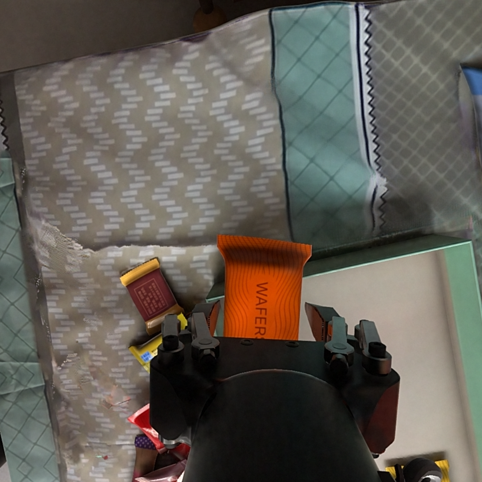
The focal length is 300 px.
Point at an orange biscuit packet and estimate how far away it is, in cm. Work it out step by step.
Location: (272, 278)
Opposite edges: (225, 285), (301, 289)
Size in the image = √((301 − 225)² + (289 − 285)²) = 76 px
True size ≈ 5.3 cm
Depth = focal length × true size / size in the image = 300 × 5.3 / 76 = 20.9 cm
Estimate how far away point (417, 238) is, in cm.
29.4
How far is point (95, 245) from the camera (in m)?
0.32
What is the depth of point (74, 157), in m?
0.31
